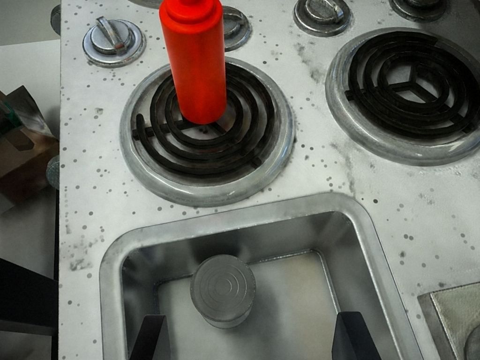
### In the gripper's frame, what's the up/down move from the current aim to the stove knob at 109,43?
0.082m up

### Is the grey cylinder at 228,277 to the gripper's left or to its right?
Left

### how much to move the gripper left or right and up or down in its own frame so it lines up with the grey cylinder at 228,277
0.011m left; 0.057m down

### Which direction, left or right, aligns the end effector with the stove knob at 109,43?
Left

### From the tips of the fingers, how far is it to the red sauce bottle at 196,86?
0.151m

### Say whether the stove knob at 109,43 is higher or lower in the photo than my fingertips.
Higher

